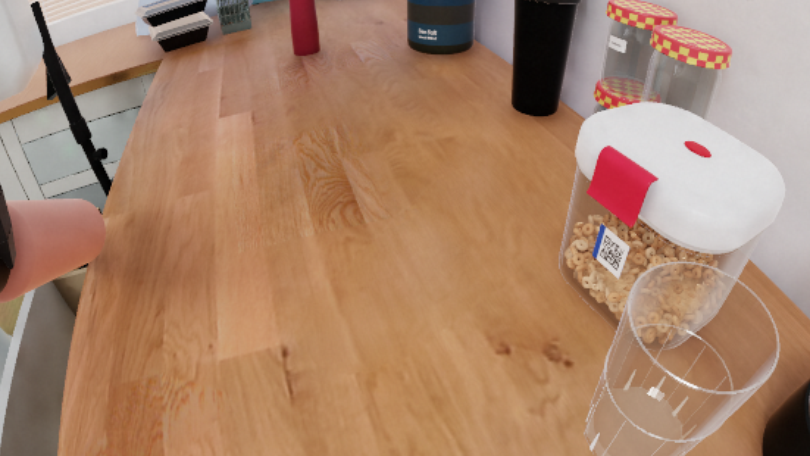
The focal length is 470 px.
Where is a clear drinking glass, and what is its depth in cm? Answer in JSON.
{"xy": [646, 412], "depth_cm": 21.1}
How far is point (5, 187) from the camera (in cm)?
85.0
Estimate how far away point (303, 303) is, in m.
0.378
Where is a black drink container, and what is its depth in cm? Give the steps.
Position in the image: (534, 80)
Opposite edges: (513, 54), (567, 61)
Apparent size = √((567 - 513)² + (61 - 54)²) = 54 px
Real size ≈ 7.4 cm
Depth = focal length · real size / apparent size = 470 · 7.4 / 54 = 64.4 cm
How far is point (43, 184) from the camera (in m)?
0.910
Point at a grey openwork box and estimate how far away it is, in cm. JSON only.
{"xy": [237, 24], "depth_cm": 100.7}
